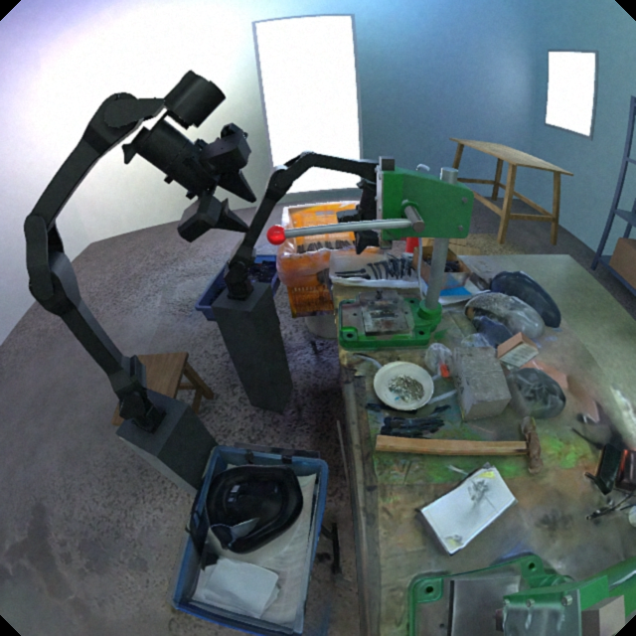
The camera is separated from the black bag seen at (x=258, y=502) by 22 inches.
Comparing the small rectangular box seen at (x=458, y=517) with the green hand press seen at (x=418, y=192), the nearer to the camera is the small rectangular box.
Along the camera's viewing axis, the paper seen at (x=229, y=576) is 18 inches out.
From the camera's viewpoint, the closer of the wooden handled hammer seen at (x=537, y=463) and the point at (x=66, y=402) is the wooden handled hammer seen at (x=537, y=463).
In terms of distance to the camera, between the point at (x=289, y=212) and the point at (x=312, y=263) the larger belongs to the point at (x=289, y=212).
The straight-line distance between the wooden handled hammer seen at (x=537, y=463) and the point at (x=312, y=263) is 33 inches.
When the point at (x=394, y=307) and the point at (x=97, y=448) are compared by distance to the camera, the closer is the point at (x=394, y=307).
